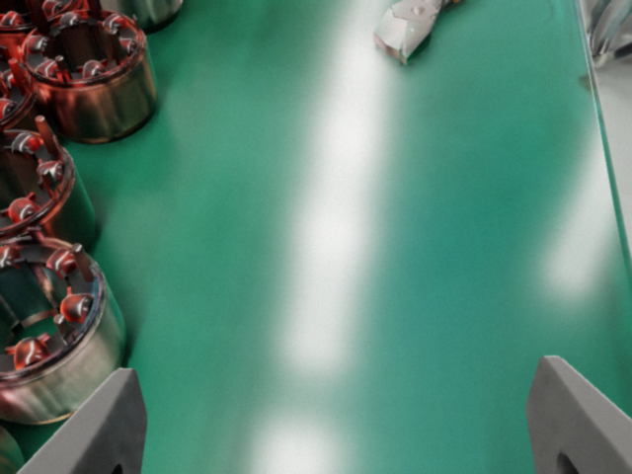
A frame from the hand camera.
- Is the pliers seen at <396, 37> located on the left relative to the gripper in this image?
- nope
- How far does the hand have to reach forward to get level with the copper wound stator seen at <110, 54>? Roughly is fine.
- ~0.19 metres
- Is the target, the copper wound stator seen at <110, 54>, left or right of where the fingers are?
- left
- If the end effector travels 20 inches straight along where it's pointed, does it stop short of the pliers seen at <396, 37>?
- nope
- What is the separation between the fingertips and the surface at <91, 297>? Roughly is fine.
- ~0.10 metres
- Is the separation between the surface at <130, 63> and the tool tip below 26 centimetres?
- yep
